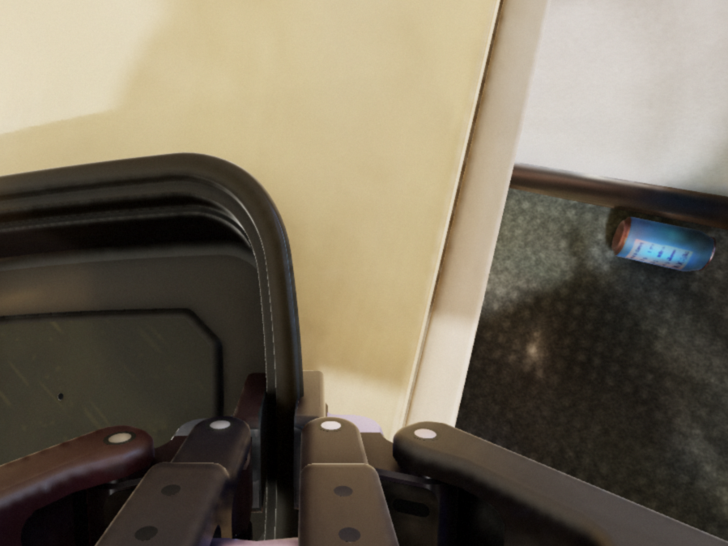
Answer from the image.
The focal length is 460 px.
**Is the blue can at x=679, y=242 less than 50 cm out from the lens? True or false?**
false

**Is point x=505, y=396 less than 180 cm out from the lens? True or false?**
true

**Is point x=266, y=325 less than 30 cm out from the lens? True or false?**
true

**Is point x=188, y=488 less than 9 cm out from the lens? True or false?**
true

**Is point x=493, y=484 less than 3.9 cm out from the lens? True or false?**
false

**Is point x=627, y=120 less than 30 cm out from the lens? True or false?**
false

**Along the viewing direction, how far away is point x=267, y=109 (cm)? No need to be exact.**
Roughly 19 cm from the viewpoint.

